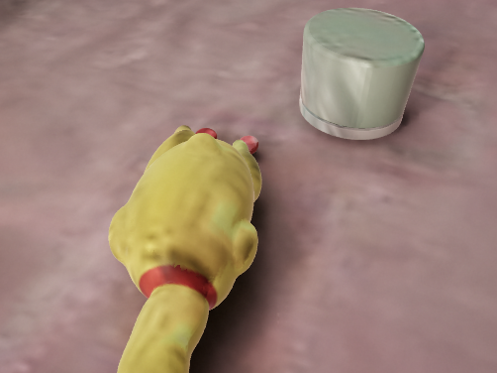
the round jar at pixel (x=378, y=53) span across	5.0cm.
camera range to the yellow rubber chicken at pixel (x=191, y=257)	17.7cm.
direct distance the yellow rubber chicken at pixel (x=191, y=257)–the round jar at pixel (x=378, y=53)	13.0cm.
the round jar at pixel (x=378, y=53) camera distance	25.5cm.
